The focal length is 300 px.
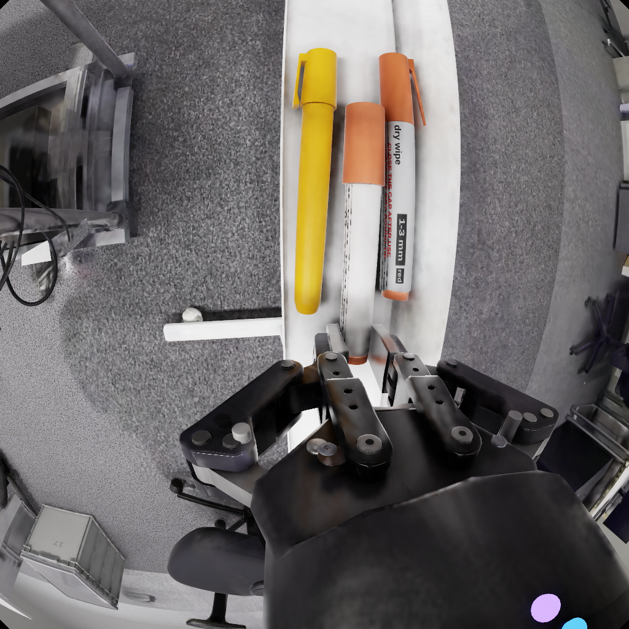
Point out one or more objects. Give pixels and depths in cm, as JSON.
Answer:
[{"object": "yellow marker", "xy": [318, 144], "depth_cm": 12.3}, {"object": "grey crate", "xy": [90, 566], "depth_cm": 90.1}, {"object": "black office chair", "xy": [228, 556], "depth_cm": 69.8}, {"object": "orange capped marker", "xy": [367, 199], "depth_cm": 13.2}]

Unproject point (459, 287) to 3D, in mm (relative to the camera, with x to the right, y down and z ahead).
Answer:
(569, -108, 1093)

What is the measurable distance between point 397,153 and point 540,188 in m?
1.43

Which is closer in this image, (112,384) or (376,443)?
(376,443)

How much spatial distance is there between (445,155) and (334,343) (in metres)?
0.11

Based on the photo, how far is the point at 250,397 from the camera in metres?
0.10

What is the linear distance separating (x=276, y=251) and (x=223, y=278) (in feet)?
0.60

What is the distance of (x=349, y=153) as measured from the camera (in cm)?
12.7

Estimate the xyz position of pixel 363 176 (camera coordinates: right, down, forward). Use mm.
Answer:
(23, -63, 127)

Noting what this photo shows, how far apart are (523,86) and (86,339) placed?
6.850ft

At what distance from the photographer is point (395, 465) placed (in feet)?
0.23

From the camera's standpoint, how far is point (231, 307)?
0.94m

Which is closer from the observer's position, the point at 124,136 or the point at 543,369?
the point at 124,136

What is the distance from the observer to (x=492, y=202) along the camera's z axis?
1006 millimetres

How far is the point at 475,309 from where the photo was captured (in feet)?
3.76

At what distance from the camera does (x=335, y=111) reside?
0.13 metres

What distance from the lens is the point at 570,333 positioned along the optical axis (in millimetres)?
1389

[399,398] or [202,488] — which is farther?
[399,398]
